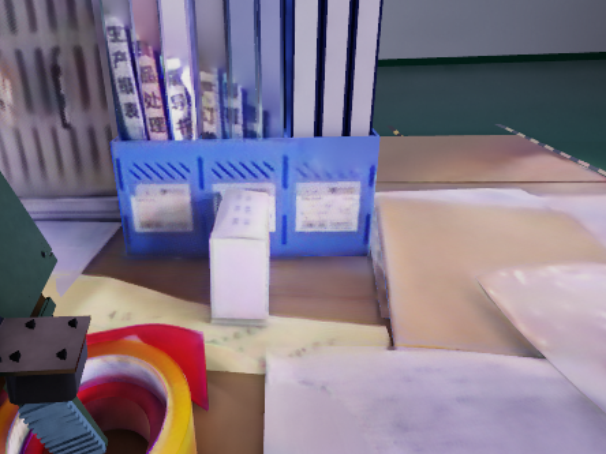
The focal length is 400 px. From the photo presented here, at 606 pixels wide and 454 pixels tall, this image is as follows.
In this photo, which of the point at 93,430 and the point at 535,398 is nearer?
the point at 93,430

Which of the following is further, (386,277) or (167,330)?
(386,277)

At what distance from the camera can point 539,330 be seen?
1.194 ft

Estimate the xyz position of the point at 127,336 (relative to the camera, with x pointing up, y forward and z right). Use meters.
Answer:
(-0.076, 0.275, -0.127)

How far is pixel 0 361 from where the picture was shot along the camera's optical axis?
129mm

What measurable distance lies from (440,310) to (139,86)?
14.20 inches

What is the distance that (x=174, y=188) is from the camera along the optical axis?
0.417 m

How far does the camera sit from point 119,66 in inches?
14.26

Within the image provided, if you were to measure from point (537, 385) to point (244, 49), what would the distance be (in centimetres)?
35.7

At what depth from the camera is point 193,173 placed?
1.352 ft

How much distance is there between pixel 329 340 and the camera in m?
0.364

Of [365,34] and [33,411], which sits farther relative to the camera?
[365,34]

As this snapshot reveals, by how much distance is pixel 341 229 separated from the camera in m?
0.462

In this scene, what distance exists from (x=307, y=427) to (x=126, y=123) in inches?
12.79

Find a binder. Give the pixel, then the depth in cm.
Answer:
[127, 115], 38.7 cm

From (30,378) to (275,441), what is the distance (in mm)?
182

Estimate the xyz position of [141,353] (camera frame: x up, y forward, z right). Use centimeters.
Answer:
(-8.3, 26.2, -11.1)

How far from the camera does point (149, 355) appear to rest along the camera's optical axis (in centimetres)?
26.2
